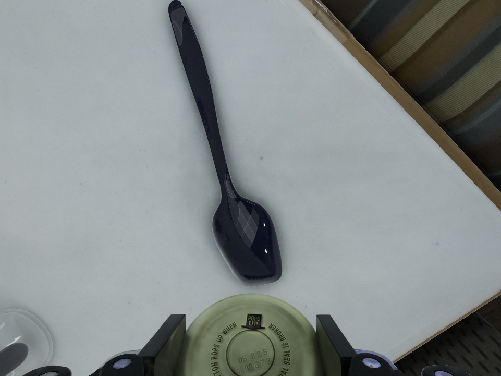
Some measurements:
Q1. Question for the scene: gripper goes 3 centimetres ahead in its facing direction — is the dark spatula seen at 252,226 still beyond it? (Y/N)
A1. Y

Q2. From the hand camera, give the dark spatula seen at 252,226's vertical offset from the gripper centerline. Use cm.
A2. Up by 4.6 centimetres

